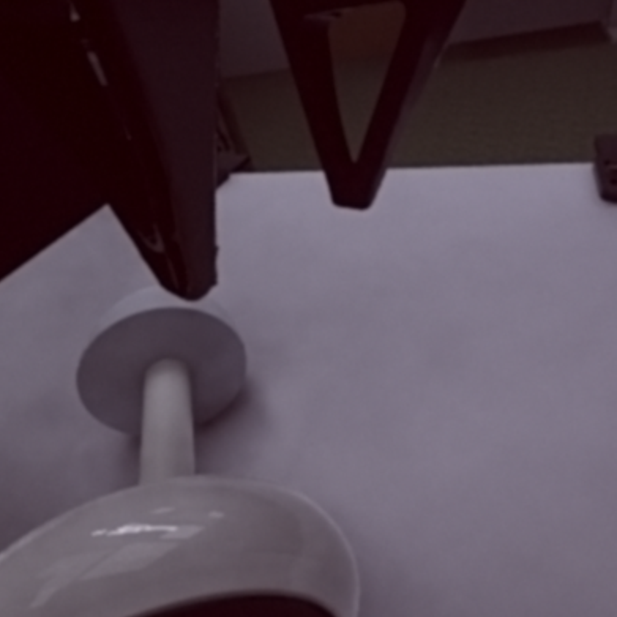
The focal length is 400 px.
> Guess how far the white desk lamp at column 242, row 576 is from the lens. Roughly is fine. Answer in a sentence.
The scene depth at the white desk lamp at column 242, row 576 is 11 centimetres.
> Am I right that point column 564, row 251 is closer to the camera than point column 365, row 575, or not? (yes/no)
No
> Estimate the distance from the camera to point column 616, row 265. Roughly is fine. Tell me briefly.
The scene depth at point column 616, row 265 is 26 centimetres.
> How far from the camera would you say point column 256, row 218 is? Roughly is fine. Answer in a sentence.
Seen from the camera, point column 256, row 218 lies at a depth of 43 centimetres.
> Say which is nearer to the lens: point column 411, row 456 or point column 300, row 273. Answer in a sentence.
Between point column 411, row 456 and point column 300, row 273, the one that comes first in depth is point column 411, row 456.
